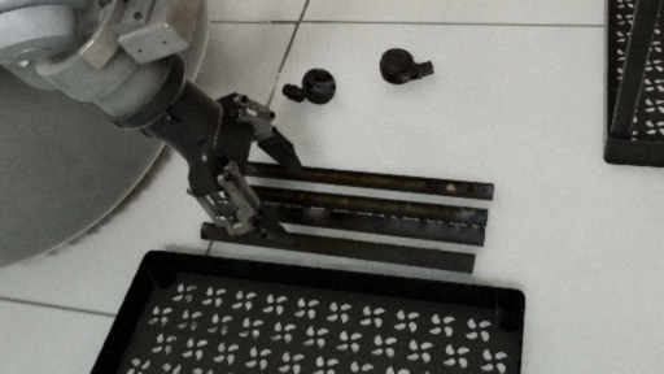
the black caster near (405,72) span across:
3.6 centimetres
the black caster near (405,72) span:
6.1 centimetres
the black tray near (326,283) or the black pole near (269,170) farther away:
The black pole
